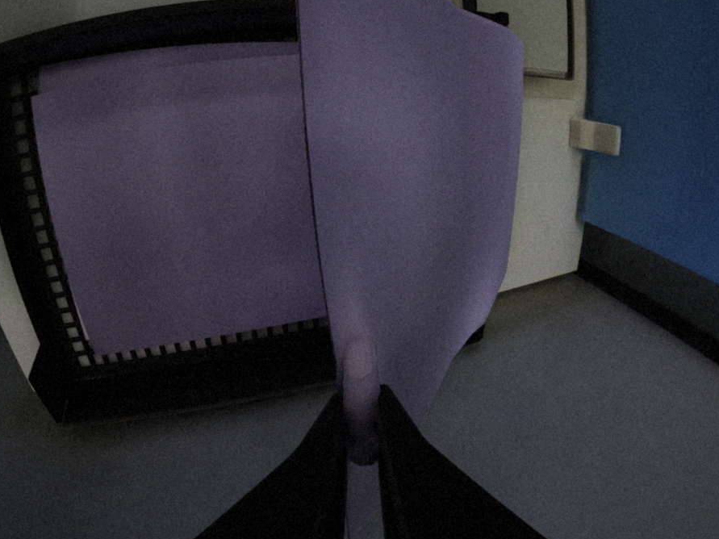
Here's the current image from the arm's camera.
<question>how far away is the surface at column 438, row 199 from the camera in this shot</question>
<answer>approximately 6.7 inches</answer>
<question>Of the two, the white paper sheet at column 407, row 83 and the surface at column 300, row 255, which one is farther back?</question>
<answer>the surface at column 300, row 255</answer>
<question>How far apart are the white paper sheet at column 407, row 83 and the surface at column 311, row 286 in real space, point to point?</question>
<answer>approximately 9.1 inches</answer>
<question>Report the point-to-point distance between the surface at column 124, row 329 and the black letter tray at column 101, row 404.</question>
<answer>approximately 2.7 inches</answer>
<question>Tell me the distance from the viewpoint to the black letter tray at column 101, row 404.</question>
<answer>approximately 11.0 inches</answer>
<question>How far from the camera would you say the surface at column 284, row 414 is?</question>
<answer>approximately 11.9 inches</answer>
